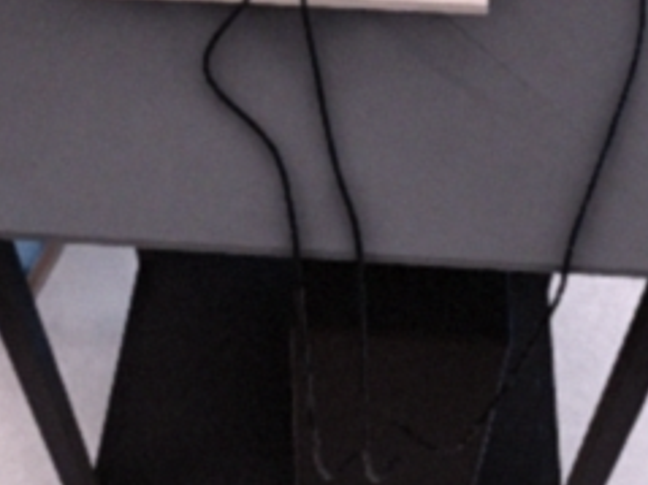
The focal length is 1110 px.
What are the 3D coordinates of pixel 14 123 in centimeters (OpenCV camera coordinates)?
(-21.4, -8.3, 76.7)

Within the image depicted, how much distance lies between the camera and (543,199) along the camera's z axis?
0.728 m

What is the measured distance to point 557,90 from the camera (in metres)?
0.788

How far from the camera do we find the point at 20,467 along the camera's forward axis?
134.4 cm

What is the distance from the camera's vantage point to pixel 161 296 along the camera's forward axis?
1280mm

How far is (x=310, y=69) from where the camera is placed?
80.1 cm

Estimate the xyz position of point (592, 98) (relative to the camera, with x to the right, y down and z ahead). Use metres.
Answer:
(0.189, -0.101, 0.784)

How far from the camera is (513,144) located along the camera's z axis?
2.484 ft

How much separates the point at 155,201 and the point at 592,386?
849 millimetres

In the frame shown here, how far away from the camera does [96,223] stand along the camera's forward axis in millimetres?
714

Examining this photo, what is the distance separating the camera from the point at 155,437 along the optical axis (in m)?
1.173

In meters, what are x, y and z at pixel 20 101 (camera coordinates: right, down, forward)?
(-0.214, -0.100, 0.780)

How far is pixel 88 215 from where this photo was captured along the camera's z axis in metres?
0.718
